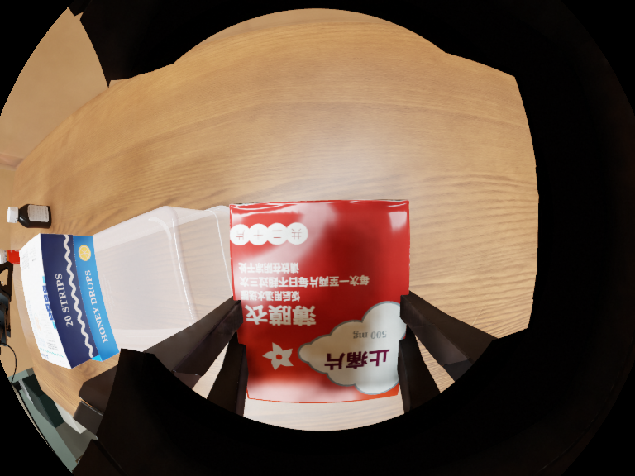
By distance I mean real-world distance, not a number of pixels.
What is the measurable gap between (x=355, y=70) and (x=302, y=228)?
26.0cm

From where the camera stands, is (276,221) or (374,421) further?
(374,421)

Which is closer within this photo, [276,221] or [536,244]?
[276,221]

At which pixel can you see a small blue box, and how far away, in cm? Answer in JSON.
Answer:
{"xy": [94, 309], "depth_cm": 13.2}

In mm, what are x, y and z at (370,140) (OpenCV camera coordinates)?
(58, -106, 238)

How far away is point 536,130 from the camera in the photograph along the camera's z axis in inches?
0.36

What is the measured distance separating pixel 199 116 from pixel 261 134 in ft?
0.308

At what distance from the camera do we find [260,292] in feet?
0.285

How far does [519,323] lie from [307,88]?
1.395 ft

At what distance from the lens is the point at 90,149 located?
25.1cm

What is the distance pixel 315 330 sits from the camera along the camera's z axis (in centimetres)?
8.7

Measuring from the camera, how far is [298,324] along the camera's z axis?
8.7cm

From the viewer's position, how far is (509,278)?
0.762 feet

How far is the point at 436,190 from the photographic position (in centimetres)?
23.5

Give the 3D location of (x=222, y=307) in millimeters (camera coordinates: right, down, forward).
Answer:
(-35, 26, 79)

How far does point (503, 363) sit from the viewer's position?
11 mm

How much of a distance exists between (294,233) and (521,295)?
1.098 ft

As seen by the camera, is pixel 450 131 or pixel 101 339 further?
pixel 450 131
